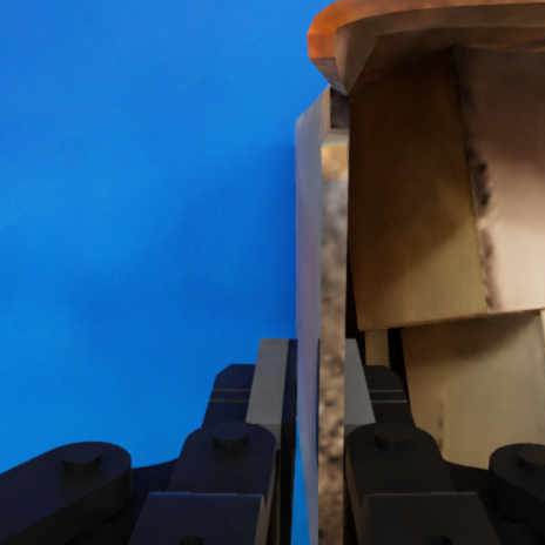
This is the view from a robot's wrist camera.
Operator: What's the range from the camera to pixel <209, 276> in millimetres?
Robot: 283
Operator: Depth estimate for pixel <344, 274>, please. (Unit: millimetres)
Robot: 102
Operator: At what distance from the camera does pixel <6, 154> appear in millimetres?
Robot: 278
